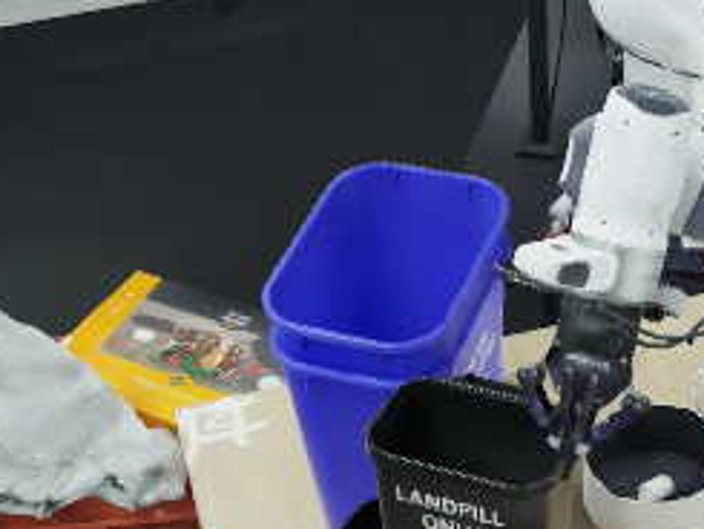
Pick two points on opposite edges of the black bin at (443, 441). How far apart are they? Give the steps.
Real span ≈ 20.4 cm
Edges: (368, 450), (571, 506)
Apparent span = √((571 − 368)² + (506 − 450)²) = 211 px
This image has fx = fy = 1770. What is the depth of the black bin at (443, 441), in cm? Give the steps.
Depth = focal length × real span / apparent span = 1770 × 20.4 / 211 = 171.1 cm
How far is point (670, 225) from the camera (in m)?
1.642
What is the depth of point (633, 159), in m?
1.520
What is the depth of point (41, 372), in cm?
222.1
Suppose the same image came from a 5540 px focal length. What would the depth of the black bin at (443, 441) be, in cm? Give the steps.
Depth = focal length × real span / apparent span = 5540 × 20.4 / 211 = 535.6 cm
